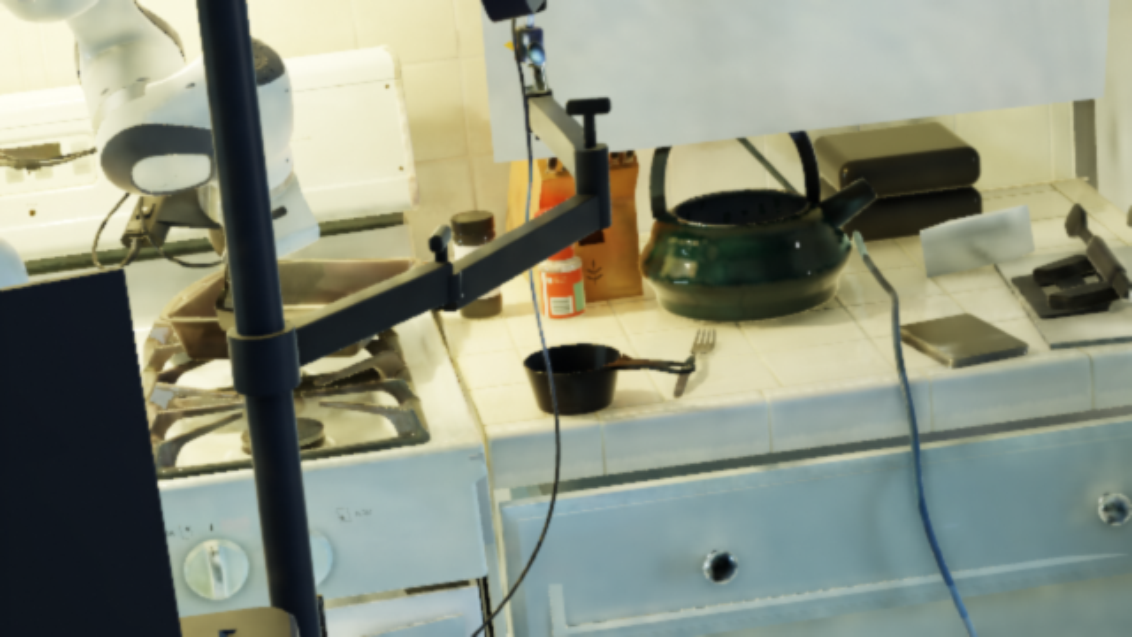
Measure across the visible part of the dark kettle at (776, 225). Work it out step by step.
Actual size ≈ 21.1 cm
Endpoints: (647, 241), (853, 217)
Size in pixels = √((853 - 647)² + (241 - 217)²) = 207 px
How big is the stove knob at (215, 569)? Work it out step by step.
Actual size ≈ 5.6 cm
Endpoints: (183, 569), (247, 569)
Size in pixels = 247 - 183 = 64 px
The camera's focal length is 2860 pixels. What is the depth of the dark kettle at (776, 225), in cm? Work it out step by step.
Distance from the camera = focal length · actual size / size in pixels = 2860 · 21.1 / 207 = 291.5 cm
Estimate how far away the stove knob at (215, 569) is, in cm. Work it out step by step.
Distance from the camera = focal length · actual size / size in pixels = 2860 · 5.6 / 64 = 250.2 cm
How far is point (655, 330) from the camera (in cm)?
287.2
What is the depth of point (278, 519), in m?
1.943
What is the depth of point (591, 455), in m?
2.615
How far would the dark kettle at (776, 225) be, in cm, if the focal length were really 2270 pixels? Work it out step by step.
Distance from the camera = focal length · actual size / size in pixels = 2270 · 21.1 / 207 = 231.4 cm
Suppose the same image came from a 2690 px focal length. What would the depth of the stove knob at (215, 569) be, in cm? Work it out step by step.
Distance from the camera = focal length · actual size / size in pixels = 2690 · 5.6 / 64 = 235.4 cm
